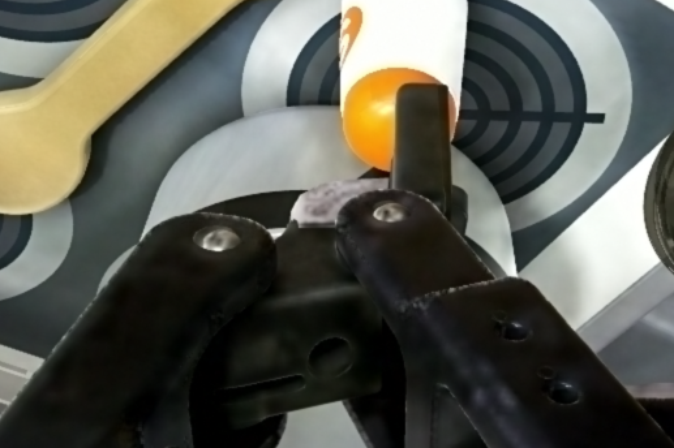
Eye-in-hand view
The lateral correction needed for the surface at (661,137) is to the right.
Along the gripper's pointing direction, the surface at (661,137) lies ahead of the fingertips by 15.4 centimeters.
